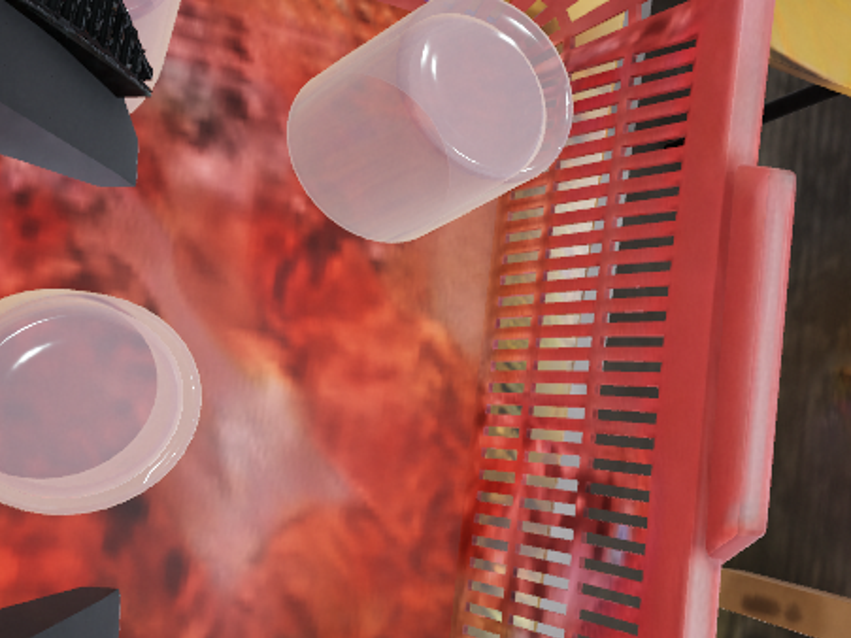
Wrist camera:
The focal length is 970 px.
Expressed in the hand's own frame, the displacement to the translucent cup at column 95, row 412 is 21 mm to the left, 5 mm down and 15 mm forward.
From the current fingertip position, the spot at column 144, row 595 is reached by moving 53 mm to the left, 64 mm down and 103 mm forward.
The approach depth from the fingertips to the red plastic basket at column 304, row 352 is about 131 mm.
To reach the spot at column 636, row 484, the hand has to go right.
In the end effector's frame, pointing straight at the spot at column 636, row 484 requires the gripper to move down.
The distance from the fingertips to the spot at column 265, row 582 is 142 mm.
